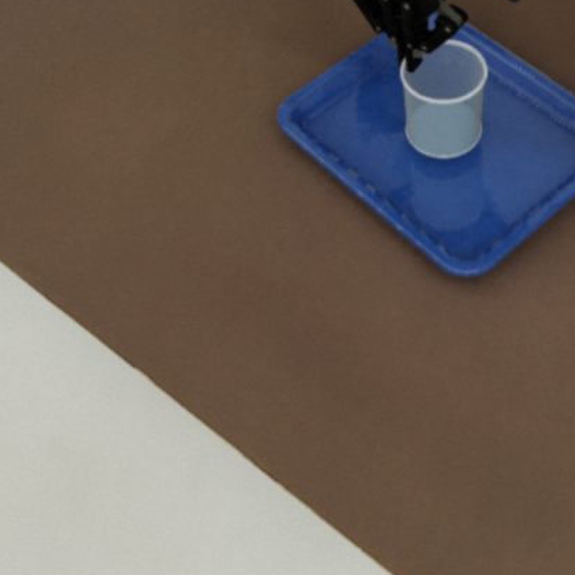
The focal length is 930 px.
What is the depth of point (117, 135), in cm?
109.2
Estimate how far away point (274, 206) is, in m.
1.015
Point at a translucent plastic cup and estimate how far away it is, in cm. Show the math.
Position in the image: (446, 104)
Edge pixels: (404, 103), (483, 95)
Apparent size = sqrt((483 - 404)**2 + (103 - 95)**2) = 79 px
Actual size ~ 8.3 cm
Distance from the camera = focal length * actual size / apparent size = 930 * 8.3 / 79 = 97.7 cm
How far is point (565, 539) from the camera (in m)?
0.785
